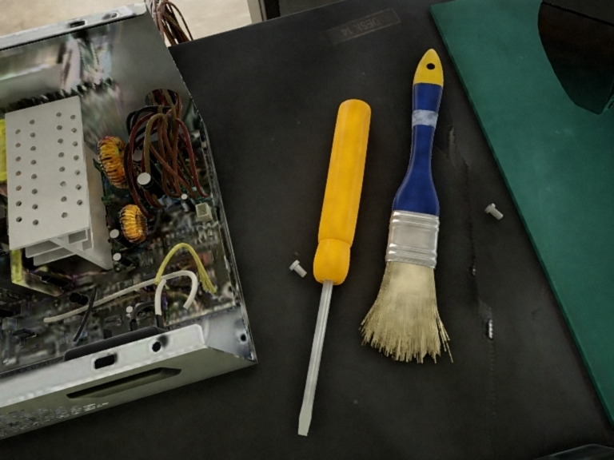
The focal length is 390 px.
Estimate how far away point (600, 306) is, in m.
0.183
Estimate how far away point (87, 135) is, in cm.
21.5
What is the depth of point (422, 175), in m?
0.206
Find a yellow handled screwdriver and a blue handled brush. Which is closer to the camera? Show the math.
Yellow handled screwdriver: at (351, 137), depth ≈ 20.7 cm
Blue handled brush: at (408, 295), depth ≈ 18.3 cm
Depths: 18.3 < 20.7
Closer: blue handled brush
